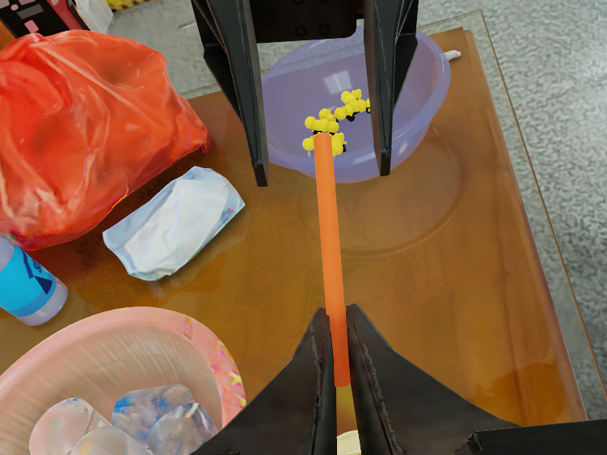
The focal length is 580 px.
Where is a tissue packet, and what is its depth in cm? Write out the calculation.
Pixel: (213, 199)
Edges: (122, 263), (231, 183)
Apparent size = sqrt((231 - 122)**2 + (263 - 183)**2) = 135 px
Actual size ~ 14.5 cm
Depth = focal length * actual size / apparent size = 580 * 14.5 / 135 = 62.3 cm
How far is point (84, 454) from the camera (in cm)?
45.8
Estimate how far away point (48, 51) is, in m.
0.609
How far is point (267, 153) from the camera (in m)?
0.189
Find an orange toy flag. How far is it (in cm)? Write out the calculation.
Pixel: (323, 141)
Edges: (321, 132), (341, 386)
Apparent size = sqrt((341 - 321)**2 + (386 - 132)**2) = 255 px
Actual size ~ 5.9 cm
Depth = focal length * actual size / apparent size = 580 * 5.9 / 255 = 13.4 cm
